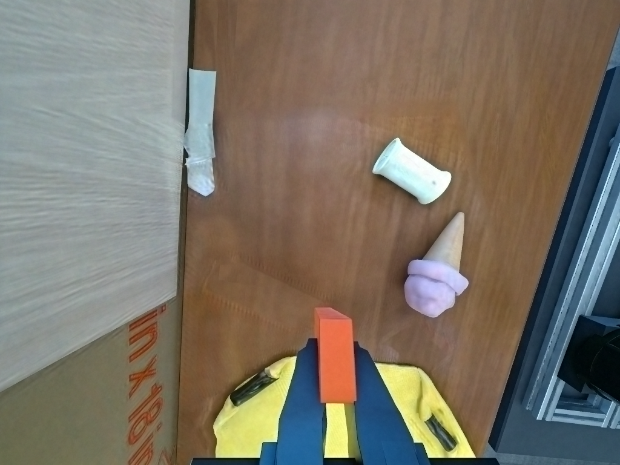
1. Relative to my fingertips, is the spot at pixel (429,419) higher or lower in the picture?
Lower
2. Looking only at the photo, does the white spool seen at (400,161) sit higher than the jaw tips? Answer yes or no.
Yes
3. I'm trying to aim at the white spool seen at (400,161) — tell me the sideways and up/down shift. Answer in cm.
right 5.5 / up 8.1
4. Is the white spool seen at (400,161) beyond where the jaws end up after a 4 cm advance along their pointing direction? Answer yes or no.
Yes
